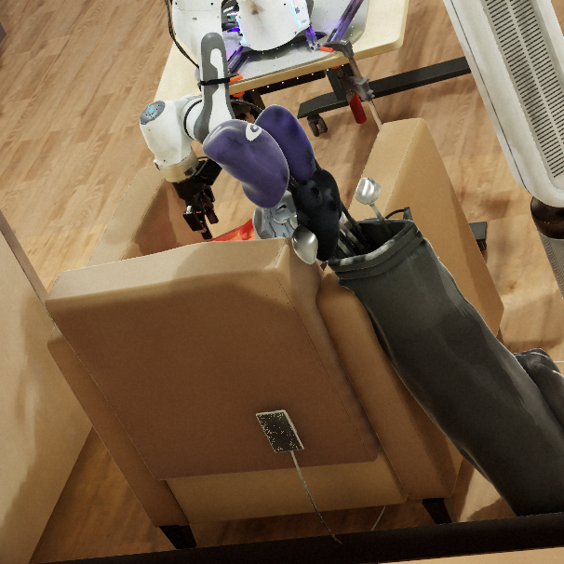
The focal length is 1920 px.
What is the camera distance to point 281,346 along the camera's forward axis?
400.2 centimetres

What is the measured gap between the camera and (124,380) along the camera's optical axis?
4196 mm

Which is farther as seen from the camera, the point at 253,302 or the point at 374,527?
the point at 374,527

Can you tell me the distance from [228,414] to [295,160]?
2.052 feet

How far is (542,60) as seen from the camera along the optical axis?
4.398 meters

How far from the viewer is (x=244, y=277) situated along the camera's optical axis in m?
3.891

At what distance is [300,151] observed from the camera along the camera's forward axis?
3.912m

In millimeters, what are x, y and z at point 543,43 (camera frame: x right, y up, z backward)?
(595, 545, -4382)

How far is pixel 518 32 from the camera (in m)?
4.346

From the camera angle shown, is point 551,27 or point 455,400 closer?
point 455,400

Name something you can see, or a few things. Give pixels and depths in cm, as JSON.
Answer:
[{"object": "golf club", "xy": [268, 178], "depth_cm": 383.4}]

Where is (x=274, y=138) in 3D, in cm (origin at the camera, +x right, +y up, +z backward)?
(-1.6, 29.2, -390.4)

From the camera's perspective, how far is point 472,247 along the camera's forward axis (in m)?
4.595

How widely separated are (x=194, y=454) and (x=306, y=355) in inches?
18.28

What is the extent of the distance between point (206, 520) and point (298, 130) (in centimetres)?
107.1

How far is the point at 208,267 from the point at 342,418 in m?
0.459

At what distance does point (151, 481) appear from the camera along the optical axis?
4.471 meters

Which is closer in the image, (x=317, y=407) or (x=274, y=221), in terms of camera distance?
(x=317, y=407)
